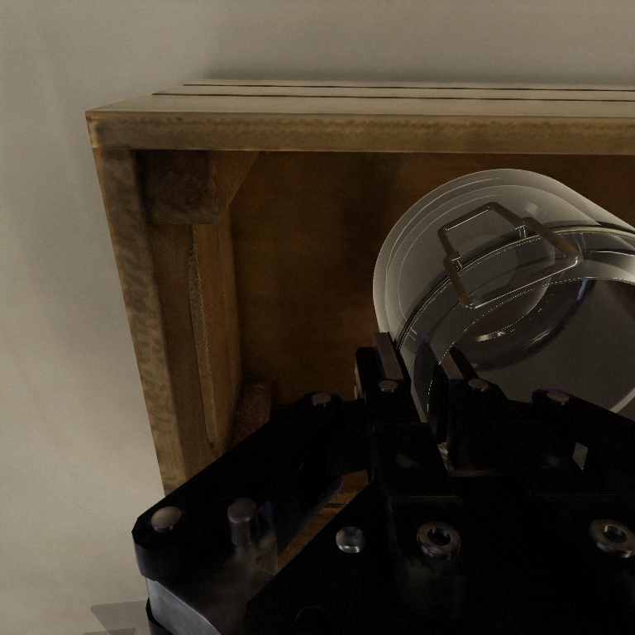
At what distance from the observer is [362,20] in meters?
0.229

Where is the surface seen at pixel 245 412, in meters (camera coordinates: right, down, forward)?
(-0.046, 0.061, 0.301)

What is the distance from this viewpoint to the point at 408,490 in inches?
3.21

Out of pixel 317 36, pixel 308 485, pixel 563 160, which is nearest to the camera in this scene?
pixel 308 485

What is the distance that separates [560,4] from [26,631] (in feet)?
2.336

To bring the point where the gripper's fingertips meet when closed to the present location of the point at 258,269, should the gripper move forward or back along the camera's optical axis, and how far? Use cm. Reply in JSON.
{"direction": "forward", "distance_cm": 11.7}

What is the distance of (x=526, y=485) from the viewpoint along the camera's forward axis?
0.275ft

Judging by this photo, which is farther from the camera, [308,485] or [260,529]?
[308,485]

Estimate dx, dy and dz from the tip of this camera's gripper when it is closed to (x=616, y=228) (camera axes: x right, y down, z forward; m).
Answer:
(0.051, -0.039, -0.041)

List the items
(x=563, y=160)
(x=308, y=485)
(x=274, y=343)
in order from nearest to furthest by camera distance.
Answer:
(x=308, y=485) < (x=563, y=160) < (x=274, y=343)

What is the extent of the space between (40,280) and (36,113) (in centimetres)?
10.2

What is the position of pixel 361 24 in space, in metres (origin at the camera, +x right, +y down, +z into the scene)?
(0.022, -0.143, 0.229)

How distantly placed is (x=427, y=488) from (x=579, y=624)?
2.7 cm

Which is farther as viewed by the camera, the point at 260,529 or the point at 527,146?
the point at 527,146

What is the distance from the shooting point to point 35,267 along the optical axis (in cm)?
29.4

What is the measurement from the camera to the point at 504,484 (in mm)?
91

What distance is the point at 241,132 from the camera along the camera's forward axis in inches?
4.86

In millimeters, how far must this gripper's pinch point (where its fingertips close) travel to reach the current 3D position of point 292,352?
156

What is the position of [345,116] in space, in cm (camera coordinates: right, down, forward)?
(0.7, -5.2, 12.2)

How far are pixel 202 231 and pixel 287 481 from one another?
133mm

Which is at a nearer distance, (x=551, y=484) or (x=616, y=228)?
(x=551, y=484)

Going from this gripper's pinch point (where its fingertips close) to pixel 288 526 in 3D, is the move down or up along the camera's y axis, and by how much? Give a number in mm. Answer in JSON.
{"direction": "down", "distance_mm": 33}

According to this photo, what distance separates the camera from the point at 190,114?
0.398 feet

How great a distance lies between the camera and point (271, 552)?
87 millimetres

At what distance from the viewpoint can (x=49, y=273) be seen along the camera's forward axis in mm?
296

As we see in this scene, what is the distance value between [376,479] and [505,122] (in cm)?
9.5

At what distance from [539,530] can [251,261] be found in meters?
0.231
